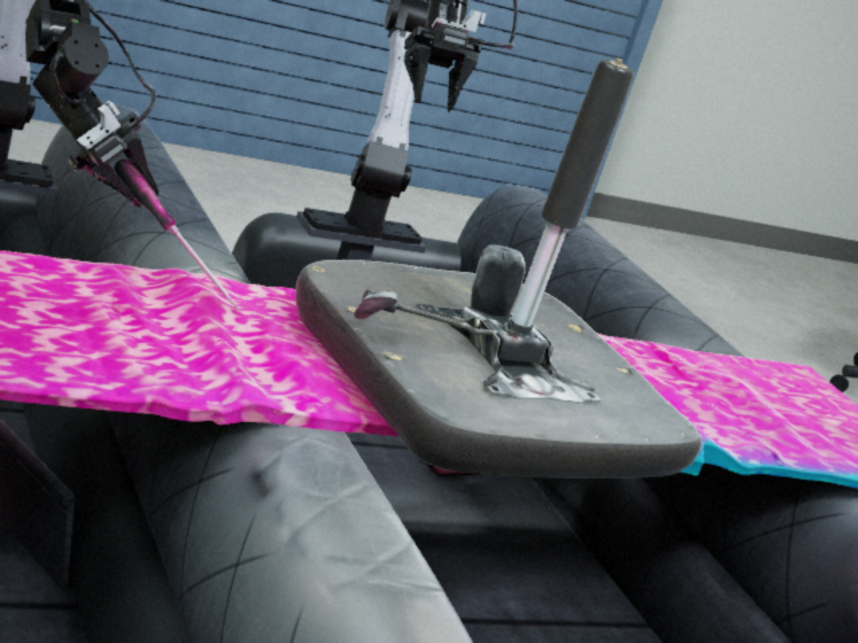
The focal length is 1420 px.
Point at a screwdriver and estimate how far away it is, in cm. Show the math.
Pixel: (146, 194)
Edges: (119, 160), (226, 298)
Span in pixels = √((226 − 119)² + (298 − 160)²) = 175 px
Real span ≈ 22.7 cm
Distance = focal length × real span ÷ span in pixels = 1420 × 22.7 ÷ 175 = 184.2 cm
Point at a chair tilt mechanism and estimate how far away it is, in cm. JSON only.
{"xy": [496, 291], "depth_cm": 188.9}
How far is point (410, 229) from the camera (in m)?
2.428
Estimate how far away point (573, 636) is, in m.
2.166
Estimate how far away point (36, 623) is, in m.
1.800
